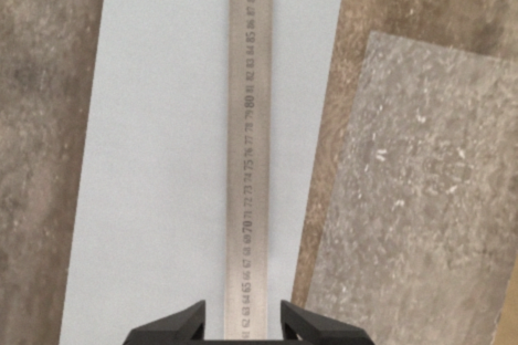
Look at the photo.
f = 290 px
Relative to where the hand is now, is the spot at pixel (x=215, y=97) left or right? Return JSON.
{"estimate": "left"}

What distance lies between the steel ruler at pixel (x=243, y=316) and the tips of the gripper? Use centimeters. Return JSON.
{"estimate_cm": 6.5}

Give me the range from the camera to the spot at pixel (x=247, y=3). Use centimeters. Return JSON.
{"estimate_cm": 22.5}

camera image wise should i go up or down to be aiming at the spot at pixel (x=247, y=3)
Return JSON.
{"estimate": "up"}

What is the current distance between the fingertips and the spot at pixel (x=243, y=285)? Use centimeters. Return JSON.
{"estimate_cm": 5.5}

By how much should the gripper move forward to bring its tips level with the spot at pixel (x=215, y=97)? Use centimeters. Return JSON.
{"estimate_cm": 6.3}

